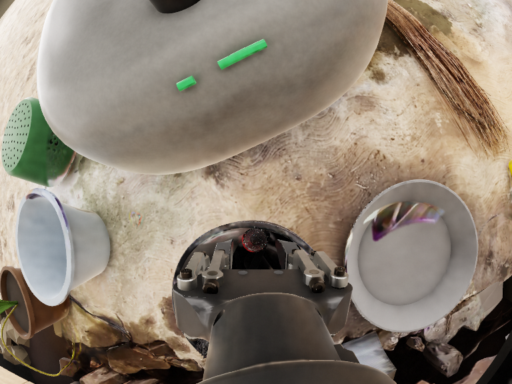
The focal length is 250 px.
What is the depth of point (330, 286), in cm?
12.0
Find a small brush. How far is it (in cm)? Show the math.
Pixel: (251, 237)
Opposite edges: (242, 239), (266, 239)
Apparent size = 266 - 242 = 24 px
Real size ~ 2.2 cm
Distance from the camera = focal length * real size / apparent size = 250 * 2.2 / 24 = 22.9 cm
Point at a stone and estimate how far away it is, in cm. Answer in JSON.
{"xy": [447, 364], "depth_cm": 26.1}
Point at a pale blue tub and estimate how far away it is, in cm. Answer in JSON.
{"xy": [73, 251], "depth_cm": 32.8}
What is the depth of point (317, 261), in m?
0.148
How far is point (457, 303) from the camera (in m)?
0.288
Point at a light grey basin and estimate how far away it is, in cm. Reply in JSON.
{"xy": [384, 258], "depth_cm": 36.6}
